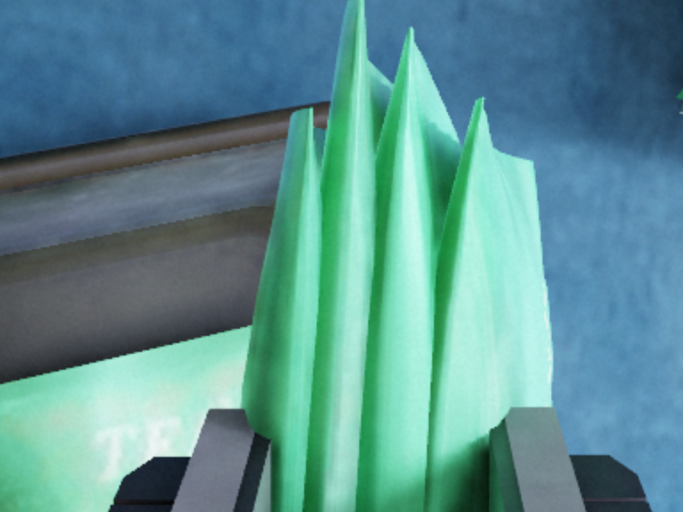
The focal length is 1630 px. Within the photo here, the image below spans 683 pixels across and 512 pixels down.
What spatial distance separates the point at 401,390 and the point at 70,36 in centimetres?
19.7

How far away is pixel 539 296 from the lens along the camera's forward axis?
188 millimetres

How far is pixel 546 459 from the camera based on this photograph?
0.463 feet

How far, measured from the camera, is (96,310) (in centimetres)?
32.3

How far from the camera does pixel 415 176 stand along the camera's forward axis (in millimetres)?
145

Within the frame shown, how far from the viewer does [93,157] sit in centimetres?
29.0

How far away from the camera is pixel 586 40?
0.37 meters

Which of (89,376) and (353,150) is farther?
(89,376)

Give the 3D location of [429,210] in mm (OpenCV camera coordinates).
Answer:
(8, -4, 146)

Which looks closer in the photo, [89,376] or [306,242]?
[306,242]

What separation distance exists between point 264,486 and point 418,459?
1.5cm

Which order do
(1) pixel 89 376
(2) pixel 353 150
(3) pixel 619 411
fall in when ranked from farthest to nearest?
(3) pixel 619 411 > (1) pixel 89 376 > (2) pixel 353 150

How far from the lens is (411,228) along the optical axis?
0.476 feet

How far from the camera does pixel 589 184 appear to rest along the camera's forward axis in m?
0.37

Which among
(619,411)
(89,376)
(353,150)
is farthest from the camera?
(619,411)

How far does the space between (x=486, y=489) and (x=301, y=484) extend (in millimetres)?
17

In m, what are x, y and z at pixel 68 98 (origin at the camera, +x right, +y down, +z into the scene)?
(-0.053, -0.031, 0.325)

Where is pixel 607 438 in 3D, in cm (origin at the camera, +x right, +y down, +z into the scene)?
(6.0, 4.1, 36.6)

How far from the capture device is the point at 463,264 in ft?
0.47

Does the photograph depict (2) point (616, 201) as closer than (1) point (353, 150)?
No

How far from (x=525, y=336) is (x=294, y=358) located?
34 millimetres

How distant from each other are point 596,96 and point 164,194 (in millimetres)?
109

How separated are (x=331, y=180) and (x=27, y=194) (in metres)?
0.15
